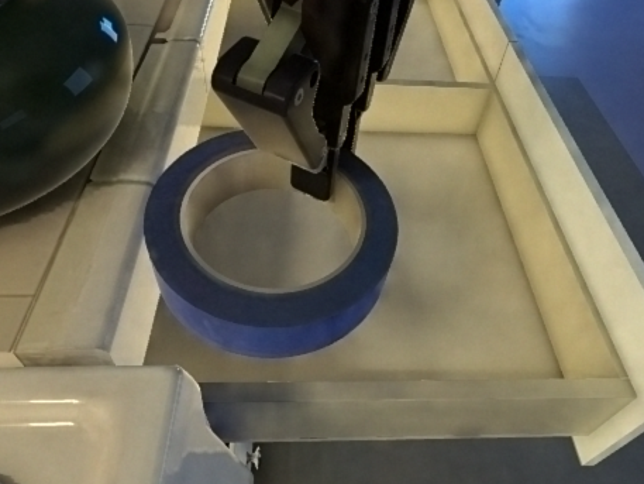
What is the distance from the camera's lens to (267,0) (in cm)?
14.6

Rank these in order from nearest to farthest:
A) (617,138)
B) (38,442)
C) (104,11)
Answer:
(38,442) → (104,11) → (617,138)

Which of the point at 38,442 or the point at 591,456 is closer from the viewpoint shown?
the point at 38,442

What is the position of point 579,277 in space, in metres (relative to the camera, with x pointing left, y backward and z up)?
(-0.205, -0.397, -0.026)

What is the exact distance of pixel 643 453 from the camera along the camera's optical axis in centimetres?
112.8

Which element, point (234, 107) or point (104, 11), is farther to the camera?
point (104, 11)

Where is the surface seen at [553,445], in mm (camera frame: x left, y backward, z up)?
(-503, -1130, -432)

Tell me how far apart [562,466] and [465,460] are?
0.680 ft

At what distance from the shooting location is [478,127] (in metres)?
0.60

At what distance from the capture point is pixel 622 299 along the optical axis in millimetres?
351

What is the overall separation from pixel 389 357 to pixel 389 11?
30.4cm

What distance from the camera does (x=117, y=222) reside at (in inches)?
10.67

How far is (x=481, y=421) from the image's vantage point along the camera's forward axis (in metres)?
0.37

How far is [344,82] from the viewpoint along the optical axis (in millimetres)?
181

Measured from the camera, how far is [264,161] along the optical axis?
24.3cm

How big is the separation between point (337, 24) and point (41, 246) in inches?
7.68

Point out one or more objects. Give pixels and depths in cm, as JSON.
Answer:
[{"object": "blue tape roll", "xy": [320, 313], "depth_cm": 19.1}]

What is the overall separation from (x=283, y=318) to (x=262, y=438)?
0.733ft
